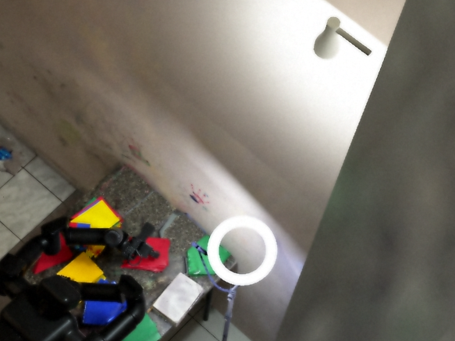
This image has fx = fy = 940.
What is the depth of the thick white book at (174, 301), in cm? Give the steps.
Actual size ≈ 21.4 cm
Edges: (162, 317), (192, 280)
Size in pixels = √((192 − 162)² + (317 − 280)²) = 48 px
Distance = focal length × actual size / size in pixels = 940 × 21.4 / 48 = 419.1 cm
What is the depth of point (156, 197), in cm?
432.3
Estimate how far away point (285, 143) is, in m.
3.157
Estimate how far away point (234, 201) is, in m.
3.789
